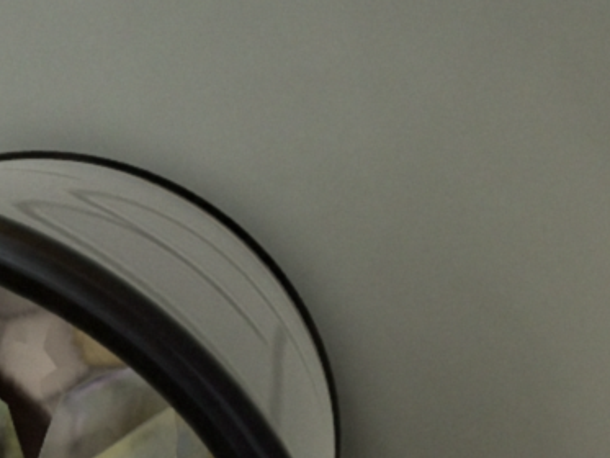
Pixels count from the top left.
* **farther of point x=318, y=401 and point x=84, y=298:** Point x=318, y=401.
* **point x=159, y=321 z distance from camera:** 4.5 inches.
* **point x=130, y=188–point x=318, y=401 distance:** 1.5 inches.
* **Euclidean point x=69, y=344–point x=159, y=321:** 3.0 inches.
* **straight-line distance point x=12, y=314 to point x=219, y=265:** 1.3 inches.
* **point x=219, y=265 z-depth:** 6.9 inches.
* **viewer distance to point x=69, y=344:** 7.3 inches.
